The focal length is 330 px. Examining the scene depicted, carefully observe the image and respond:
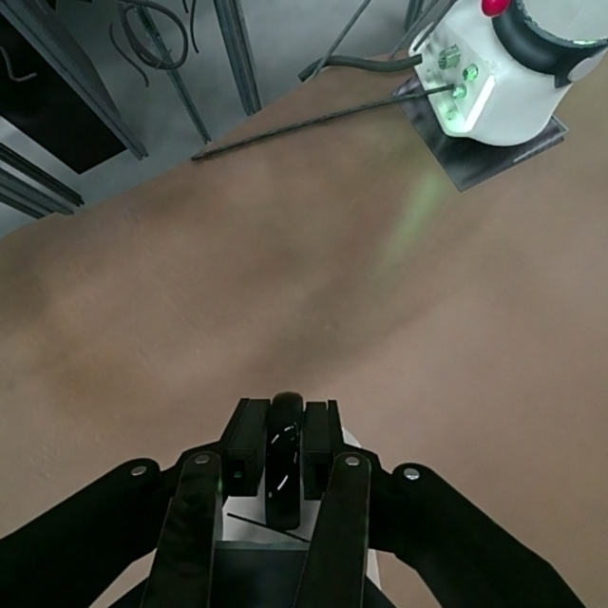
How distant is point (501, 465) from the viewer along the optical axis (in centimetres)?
40.1

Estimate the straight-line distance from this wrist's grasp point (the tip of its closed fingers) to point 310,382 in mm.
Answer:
262

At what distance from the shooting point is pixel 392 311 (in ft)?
1.42

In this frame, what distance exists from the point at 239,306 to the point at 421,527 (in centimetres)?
37.4

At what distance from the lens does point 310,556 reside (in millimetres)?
70

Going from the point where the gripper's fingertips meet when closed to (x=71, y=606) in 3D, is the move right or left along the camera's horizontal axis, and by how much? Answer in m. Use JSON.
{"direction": "left", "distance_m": 0.050}

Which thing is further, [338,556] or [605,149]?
[605,149]

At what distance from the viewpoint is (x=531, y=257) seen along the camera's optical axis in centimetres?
43.7

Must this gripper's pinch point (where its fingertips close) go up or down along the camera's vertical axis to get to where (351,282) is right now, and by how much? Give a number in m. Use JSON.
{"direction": "up", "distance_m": 0.087}

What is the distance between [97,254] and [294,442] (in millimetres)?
451

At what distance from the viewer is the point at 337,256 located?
0.45 metres

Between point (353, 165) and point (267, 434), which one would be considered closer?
point (267, 434)

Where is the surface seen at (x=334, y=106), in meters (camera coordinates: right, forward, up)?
(0.045, 0.481, 0.289)

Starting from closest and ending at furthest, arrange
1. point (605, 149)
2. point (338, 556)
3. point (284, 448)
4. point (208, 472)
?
1. point (338, 556)
2. point (208, 472)
3. point (284, 448)
4. point (605, 149)

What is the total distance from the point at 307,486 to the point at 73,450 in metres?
0.44

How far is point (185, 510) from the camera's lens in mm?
84

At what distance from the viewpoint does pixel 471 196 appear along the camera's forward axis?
0.45 meters

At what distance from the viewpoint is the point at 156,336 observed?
44.1 cm

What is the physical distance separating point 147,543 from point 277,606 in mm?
59

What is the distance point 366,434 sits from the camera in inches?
16.24

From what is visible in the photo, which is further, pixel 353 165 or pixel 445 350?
pixel 353 165

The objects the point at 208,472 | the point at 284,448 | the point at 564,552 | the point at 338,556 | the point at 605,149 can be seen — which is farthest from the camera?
the point at 605,149

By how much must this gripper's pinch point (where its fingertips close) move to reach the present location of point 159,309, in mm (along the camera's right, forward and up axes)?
(-189, 280, 52)

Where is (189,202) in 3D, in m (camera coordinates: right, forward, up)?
(-0.163, 0.468, 0.144)

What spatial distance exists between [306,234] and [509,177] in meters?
0.29

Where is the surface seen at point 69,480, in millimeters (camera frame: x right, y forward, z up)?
(-299, 419, -225)

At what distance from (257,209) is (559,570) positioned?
578mm
